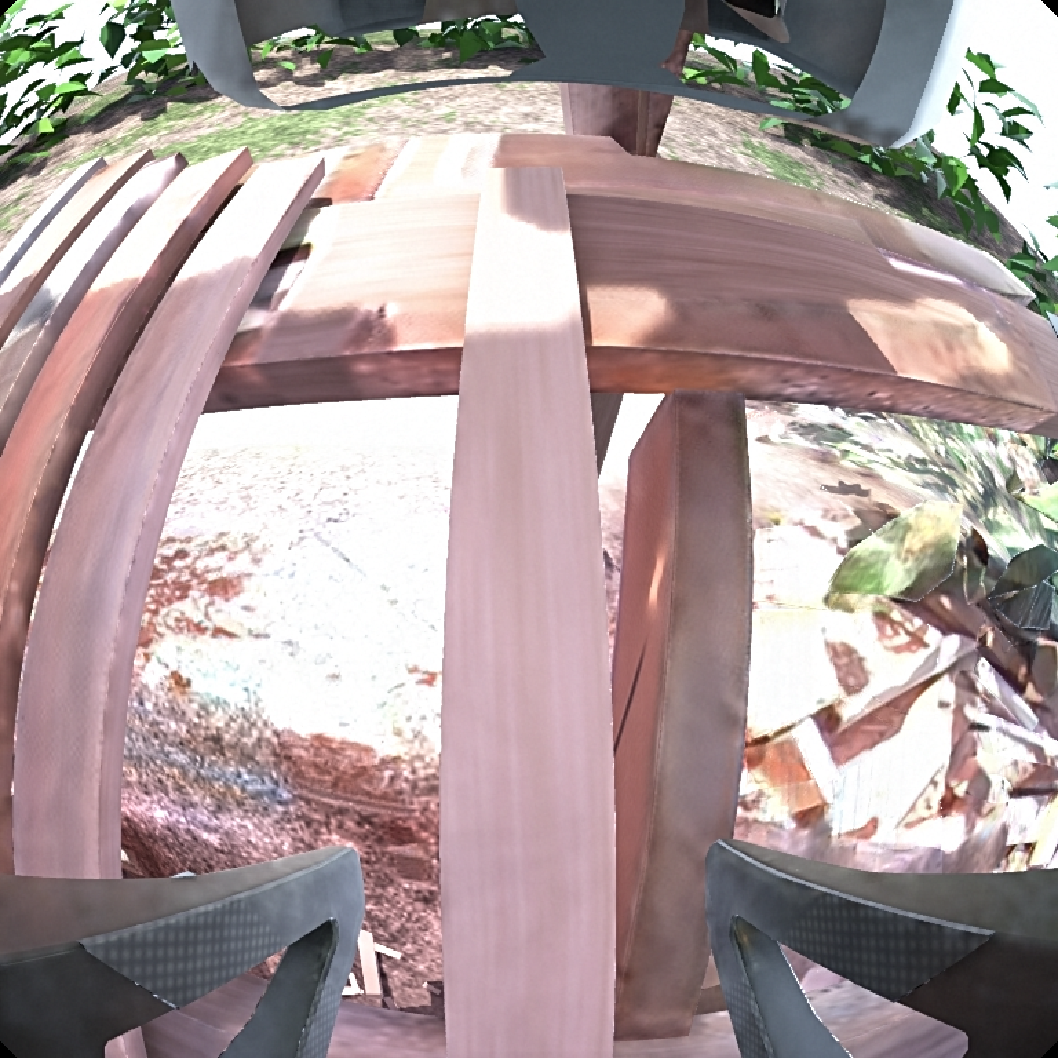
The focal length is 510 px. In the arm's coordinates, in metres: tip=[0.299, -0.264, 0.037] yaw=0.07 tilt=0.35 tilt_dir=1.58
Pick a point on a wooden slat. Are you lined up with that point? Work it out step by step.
Wooden slat: pixel (500, 980)
Where the gripper would land: (531, 855)
Offset right in the picture ≈ -0.007 m
Offset up in the picture ≈ -0.031 m
Picture right, in the arm's axes = (cos(yaw), sin(yaw)) = (cos(0.07), sin(0.07)) = (0.998, 0.070)
Picture up, in the arm's axes = (-sin(yaw), cos(yaw)) = (-0.070, 0.998)
Move = offset right * picture right + offset up * picture up = -0.007 * (0.998, 0.070) + (-0.031) * (-0.070, 0.998) = (-0.005, -0.031) m
New position = tip + move = (0.299, -0.264) + (-0.005, -0.031) = (0.294, -0.295) m
Length of the move = sqrt((-0.005)^2 + (-0.031)^2) = 0.031 m
Lined up (within 0.02 m)? 0.031 >= 0.02, so no
